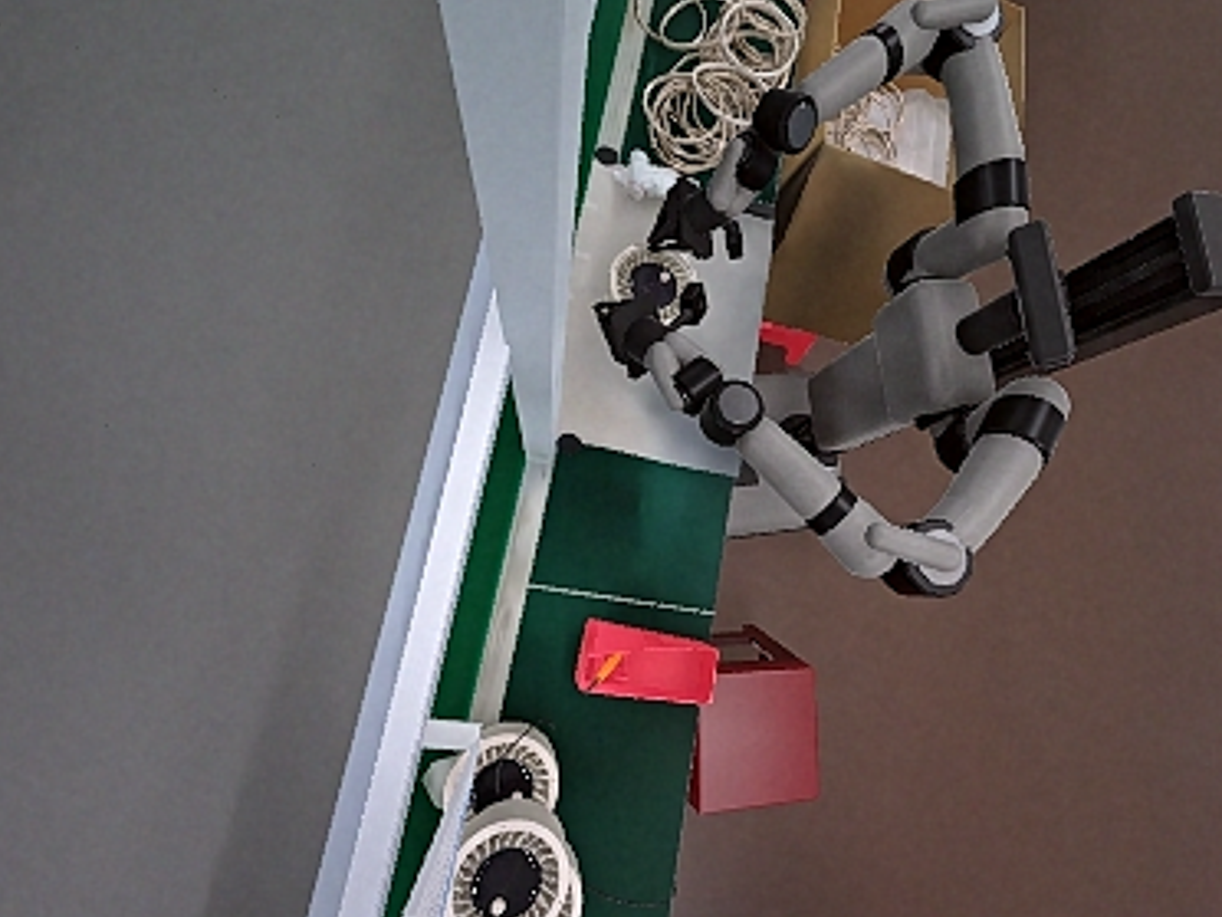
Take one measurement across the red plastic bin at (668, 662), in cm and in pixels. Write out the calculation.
Real size ≈ 10.0 cm
Edges: (641, 696), (655, 631)
Size in pixels = √((655 - 641)² + (696 - 631)²) = 66 px
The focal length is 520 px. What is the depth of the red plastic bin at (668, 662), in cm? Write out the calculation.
Distance = focal length · real size / size in pixels = 520 · 10.0 / 66 = 78.8 cm
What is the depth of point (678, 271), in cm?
85.6
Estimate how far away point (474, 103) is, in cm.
18.0
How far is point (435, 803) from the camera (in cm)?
71.2
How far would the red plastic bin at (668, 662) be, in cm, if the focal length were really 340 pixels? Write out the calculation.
Distance = focal length · real size / size in pixels = 340 · 10.0 / 66 = 51.5 cm
